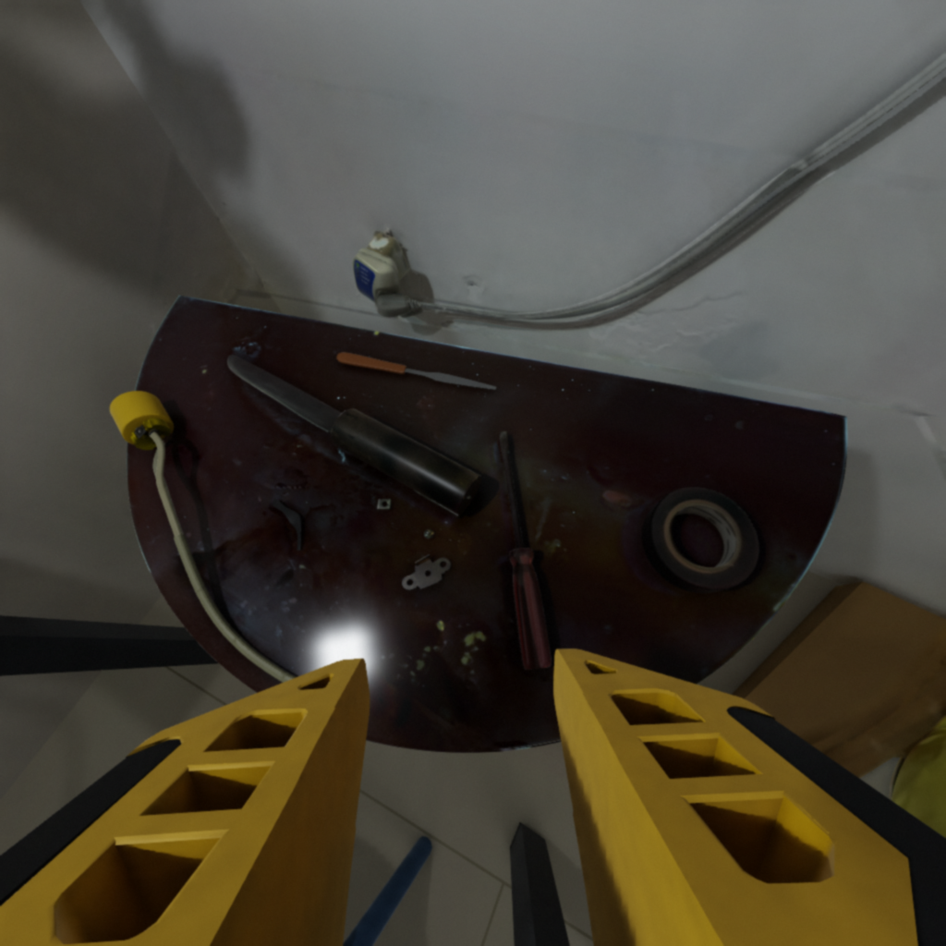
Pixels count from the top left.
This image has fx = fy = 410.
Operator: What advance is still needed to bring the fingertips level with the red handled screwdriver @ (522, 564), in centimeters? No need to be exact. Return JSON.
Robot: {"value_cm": 14}
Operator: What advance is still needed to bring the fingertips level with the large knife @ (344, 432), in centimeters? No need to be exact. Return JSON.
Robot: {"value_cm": 20}
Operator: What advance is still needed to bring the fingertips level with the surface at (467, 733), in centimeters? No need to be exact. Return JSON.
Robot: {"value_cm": 9}
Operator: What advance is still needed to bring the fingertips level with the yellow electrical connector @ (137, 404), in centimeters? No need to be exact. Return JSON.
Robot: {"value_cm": 23}
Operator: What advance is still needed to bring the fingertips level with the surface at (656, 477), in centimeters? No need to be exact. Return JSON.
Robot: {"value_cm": 19}
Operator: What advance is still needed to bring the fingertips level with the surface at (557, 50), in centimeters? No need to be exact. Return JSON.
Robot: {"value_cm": 31}
